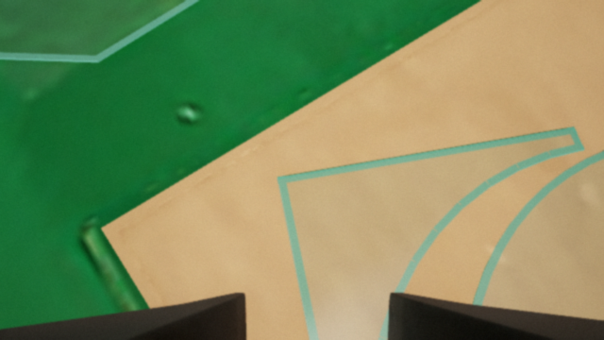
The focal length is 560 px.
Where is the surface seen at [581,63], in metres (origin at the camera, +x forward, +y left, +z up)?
(0.200, -0.100, 0.038)

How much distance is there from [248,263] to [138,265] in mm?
32

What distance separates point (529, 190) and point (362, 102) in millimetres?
61

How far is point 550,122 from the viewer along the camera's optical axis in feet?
0.617

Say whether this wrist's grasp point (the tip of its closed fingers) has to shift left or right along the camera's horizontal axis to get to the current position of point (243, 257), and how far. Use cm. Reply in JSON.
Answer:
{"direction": "left", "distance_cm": 2.1}

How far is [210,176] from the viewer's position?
17.7 centimetres

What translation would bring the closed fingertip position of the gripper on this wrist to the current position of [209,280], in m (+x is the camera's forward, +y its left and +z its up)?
(0.036, 0.030, 0.002)

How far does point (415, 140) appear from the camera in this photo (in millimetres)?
184

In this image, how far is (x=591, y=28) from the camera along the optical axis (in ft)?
0.680

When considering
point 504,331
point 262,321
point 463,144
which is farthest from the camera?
point 463,144

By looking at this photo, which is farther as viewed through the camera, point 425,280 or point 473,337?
point 425,280

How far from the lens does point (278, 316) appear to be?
0.157m

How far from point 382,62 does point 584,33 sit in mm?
77

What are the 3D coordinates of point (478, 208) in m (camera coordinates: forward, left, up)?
(0.173, -0.055, -0.012)

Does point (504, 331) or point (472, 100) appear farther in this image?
point (472, 100)

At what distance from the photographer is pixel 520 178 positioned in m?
0.178

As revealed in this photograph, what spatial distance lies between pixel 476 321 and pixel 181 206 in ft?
0.389

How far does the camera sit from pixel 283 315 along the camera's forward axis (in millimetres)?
157

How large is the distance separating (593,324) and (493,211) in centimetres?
11.4

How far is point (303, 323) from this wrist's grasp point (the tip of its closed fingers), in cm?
3.3

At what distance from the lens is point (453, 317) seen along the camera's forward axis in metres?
0.077

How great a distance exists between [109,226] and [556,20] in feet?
0.570

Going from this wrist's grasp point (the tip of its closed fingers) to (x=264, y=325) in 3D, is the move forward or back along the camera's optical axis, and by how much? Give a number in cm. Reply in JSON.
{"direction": "forward", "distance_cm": 3.1}

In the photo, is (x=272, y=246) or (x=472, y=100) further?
(x=472, y=100)

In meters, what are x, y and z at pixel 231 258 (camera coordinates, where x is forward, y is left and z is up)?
(0.164, 0.021, -0.026)

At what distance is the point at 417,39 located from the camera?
203 mm

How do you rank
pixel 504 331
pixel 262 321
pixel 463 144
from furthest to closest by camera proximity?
pixel 463 144 → pixel 262 321 → pixel 504 331
